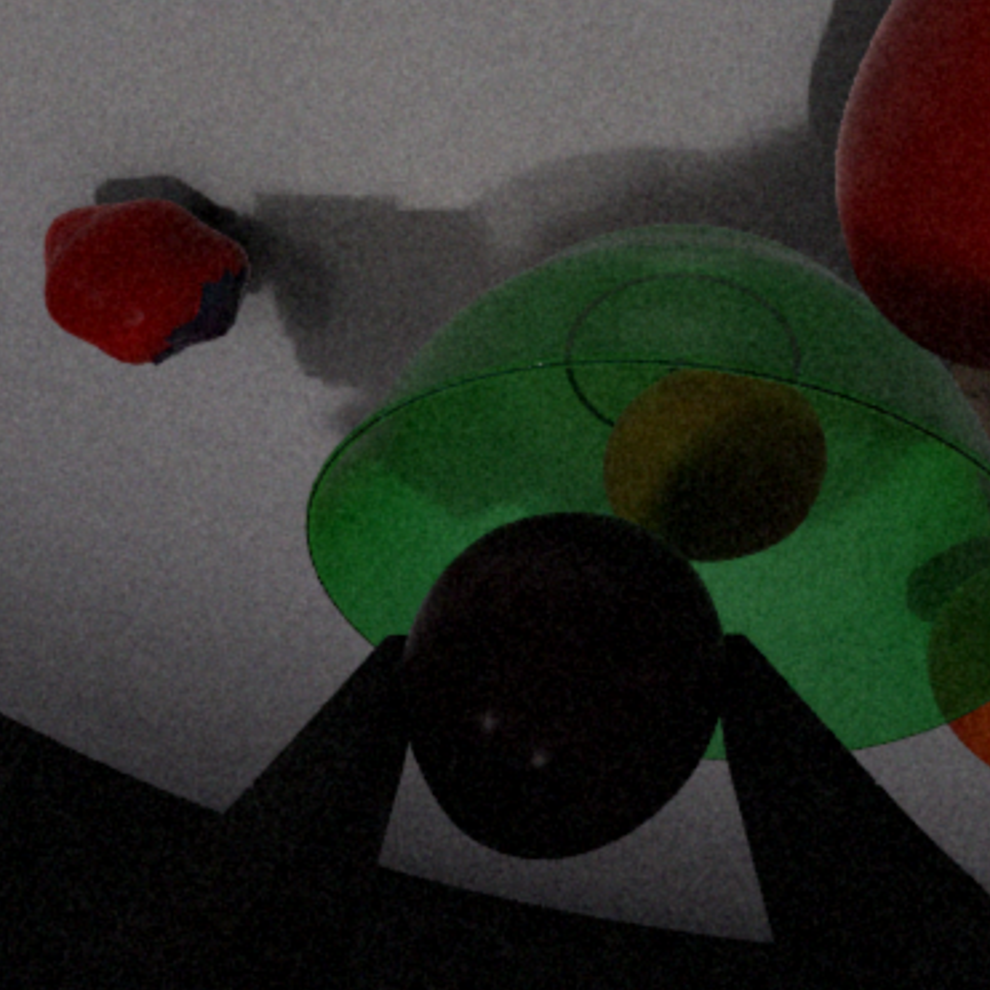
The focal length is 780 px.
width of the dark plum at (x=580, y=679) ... 4.8cm
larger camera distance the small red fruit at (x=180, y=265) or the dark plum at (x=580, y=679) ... the small red fruit
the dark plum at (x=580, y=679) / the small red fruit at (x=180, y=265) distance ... 14.6cm
